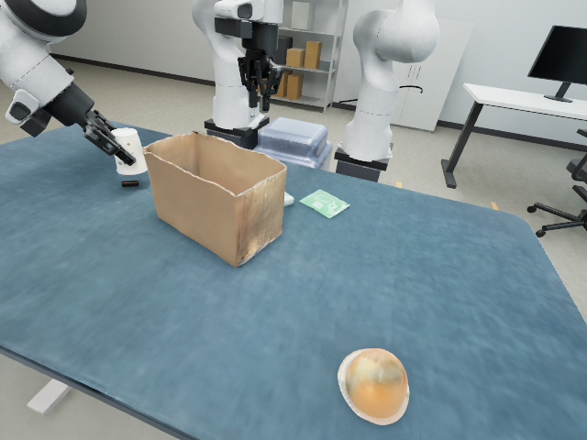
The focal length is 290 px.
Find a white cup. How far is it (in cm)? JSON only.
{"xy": [127, 136], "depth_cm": 61.1}
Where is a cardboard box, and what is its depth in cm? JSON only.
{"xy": [226, 179], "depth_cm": 61.7}
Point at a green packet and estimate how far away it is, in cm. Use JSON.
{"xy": [326, 201], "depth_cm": 71.2}
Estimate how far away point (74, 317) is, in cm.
41.2
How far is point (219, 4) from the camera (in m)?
0.53
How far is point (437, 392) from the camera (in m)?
0.37
